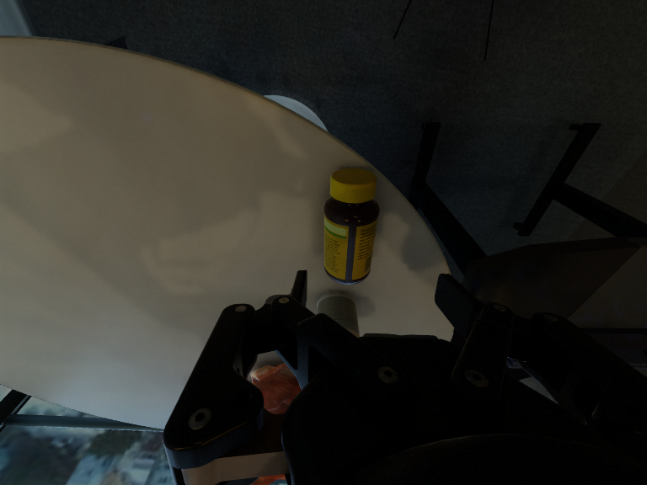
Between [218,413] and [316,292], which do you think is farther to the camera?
[316,292]

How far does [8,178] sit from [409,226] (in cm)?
39.7

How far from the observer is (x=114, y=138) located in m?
0.204

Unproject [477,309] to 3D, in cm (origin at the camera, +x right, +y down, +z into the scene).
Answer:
(7.7, 3.3, 11.8)

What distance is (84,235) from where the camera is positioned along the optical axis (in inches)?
10.50

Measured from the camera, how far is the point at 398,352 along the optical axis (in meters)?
0.086

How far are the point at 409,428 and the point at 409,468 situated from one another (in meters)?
0.031

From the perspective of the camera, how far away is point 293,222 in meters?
0.254

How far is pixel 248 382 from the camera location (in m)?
0.070

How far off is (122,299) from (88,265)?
6.5 cm

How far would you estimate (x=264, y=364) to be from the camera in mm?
442

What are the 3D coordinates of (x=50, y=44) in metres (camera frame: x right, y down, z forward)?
(-0.191, -0.139, 0.167)

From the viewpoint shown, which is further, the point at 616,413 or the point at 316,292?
the point at 316,292

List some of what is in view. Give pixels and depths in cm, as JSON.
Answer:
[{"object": "yellow-capped bottle", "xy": [346, 258], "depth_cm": 21.8}]

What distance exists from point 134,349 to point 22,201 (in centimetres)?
28.6

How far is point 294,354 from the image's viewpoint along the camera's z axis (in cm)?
10.9

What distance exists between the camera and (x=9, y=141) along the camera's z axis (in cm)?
20.7

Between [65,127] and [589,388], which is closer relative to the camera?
[589,388]
